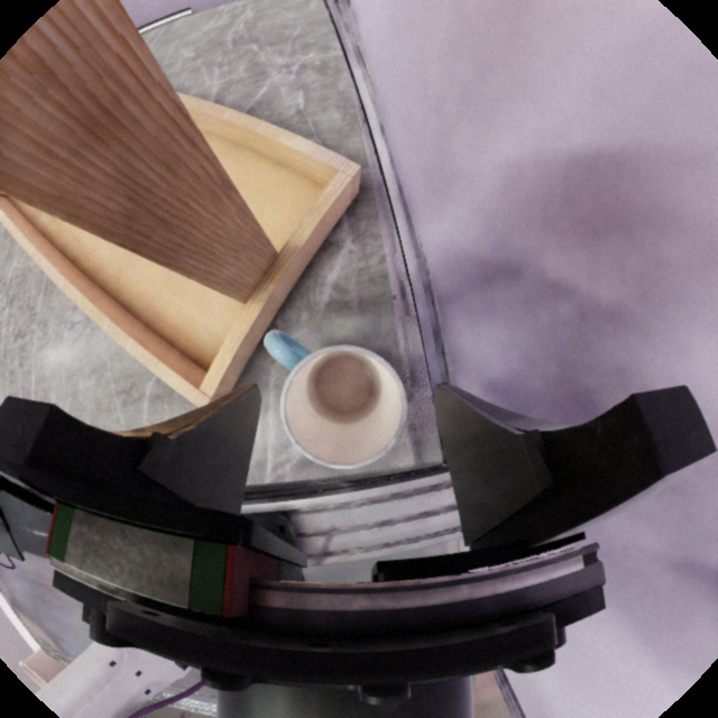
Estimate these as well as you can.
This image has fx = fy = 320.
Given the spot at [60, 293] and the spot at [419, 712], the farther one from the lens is the spot at [60, 293].
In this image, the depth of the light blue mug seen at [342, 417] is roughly 28.3 cm.
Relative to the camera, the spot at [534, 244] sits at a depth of 13.2 cm.
